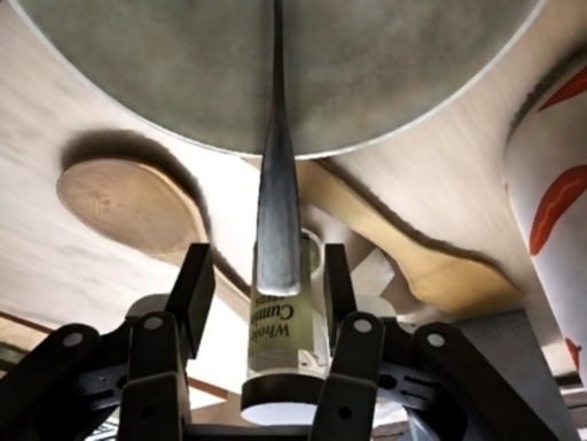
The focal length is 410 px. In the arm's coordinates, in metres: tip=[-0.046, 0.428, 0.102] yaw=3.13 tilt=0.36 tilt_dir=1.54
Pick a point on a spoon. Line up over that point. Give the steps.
Spoon: at (288, 272)
Spot straight below the gripper: (269, 243)
Gap right in the picture ≈ 0.007 m
Gap up in the picture ≈ -0.013 m
Picture right, in the arm's axes = (cos(yaw), sin(yaw)) = (cos(3.13), sin(3.13)) = (-1.000, 0.012)
Picture up, in the arm's axes = (-sin(yaw), cos(yaw)) = (-0.012, -1.000)
Move = gap right × picture right + gap up × picture up = 0.007 × (-1.000, 0.012) + (-0.013) × (-0.012, -1.000) = (-0.007, 0.013) m
Target = tip + move = (-0.046, 0.428) + (-0.007, 0.013) = (-0.053, 0.441) m
Distance to move = √((-0.007)² + 0.013²) = 0.015 m
Lined up to begin with (within 0.02 m)? 0.015 < 0.02, so yes
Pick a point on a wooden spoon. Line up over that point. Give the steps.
Wooden spoon: at (102, 187)
Spot straight below the gripper: (269, 243)
Gap right in the picture ≈ -0.098 m
Gap up in the picture ≈ -0.034 m (as if seen from straight overhead; perspective puts the point's pixel above the landing spot)
Picture right, in the arm's axes = (cos(yaw), sin(yaw)) = (cos(3.13), sin(3.13)) = (-1.000, 0.012)
Picture up, in the arm's axes = (-sin(yaw), cos(yaw)) = (-0.012, -1.000)
Move = gap right × picture right + gap up × picture up = -0.098 × (-1.000, 0.012) + (-0.034) × (-0.012, -1.000) = (0.098, 0.033) m
Target = tip + move = (-0.046, 0.428) + (0.098, 0.033) = (0.052, 0.461) m
Distance to move = √(0.098² + 0.033²) = 0.103 m
Lined up to begin with (within 0.02 m)? 0.103 ≥ 0.02, so no
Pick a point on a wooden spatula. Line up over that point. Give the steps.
Wooden spatula: at (467, 279)
Spot straight below the gripper: (269, 243)
Gap right in the picture ≈ 0.139 m
Gap up in the picture ≈ -0.133 m
Picture right, in the arm's axes = (cos(yaw), sin(yaw)) = (cos(3.13), sin(3.13)) = (-1.000, 0.012)
Picture up, in the arm's axes = (-sin(yaw), cos(yaw)) = (-0.012, -1.000)
Move = gap right × picture right + gap up × picture up = 0.139 × (-1.000, 0.012) + (-0.133) × (-0.012, -1.000) = (-0.137, 0.135) m
Target = tip + move = (-0.046, 0.428) + (-0.137, 0.135) = (-0.183, 0.563) m
Distance to move = √((-0.137)² + 0.135²) = 0.192 m
Lined up to begin with (within 0.02 m)? 0.192 ≥ 0.02, so no
